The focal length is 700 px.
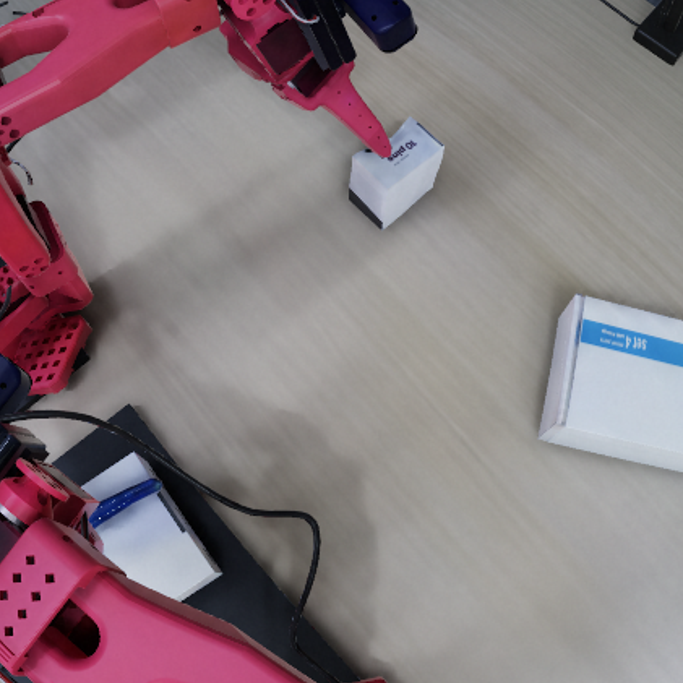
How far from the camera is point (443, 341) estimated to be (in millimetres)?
501

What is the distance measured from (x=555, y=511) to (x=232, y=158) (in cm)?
36.7

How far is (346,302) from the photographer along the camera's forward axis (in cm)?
51.1

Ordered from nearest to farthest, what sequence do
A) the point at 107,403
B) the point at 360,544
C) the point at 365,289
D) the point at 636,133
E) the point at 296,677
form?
1. the point at 296,677
2. the point at 360,544
3. the point at 107,403
4. the point at 365,289
5. the point at 636,133

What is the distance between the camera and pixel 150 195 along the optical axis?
21.34 inches

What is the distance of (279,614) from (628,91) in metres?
0.523

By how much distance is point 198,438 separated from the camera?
47.5cm

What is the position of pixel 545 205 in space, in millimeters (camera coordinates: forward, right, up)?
(541, 165, 105)

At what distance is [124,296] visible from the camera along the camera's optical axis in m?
0.511

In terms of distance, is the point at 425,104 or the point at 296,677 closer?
the point at 296,677

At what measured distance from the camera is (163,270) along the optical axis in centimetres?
51.9

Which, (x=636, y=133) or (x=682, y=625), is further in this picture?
(x=636, y=133)

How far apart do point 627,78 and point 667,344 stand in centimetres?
28.3

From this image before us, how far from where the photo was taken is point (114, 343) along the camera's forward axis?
498 millimetres

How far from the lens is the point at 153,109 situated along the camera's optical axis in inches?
22.57

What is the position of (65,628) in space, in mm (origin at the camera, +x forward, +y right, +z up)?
(232, -97, -109)

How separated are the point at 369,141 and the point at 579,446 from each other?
249 millimetres
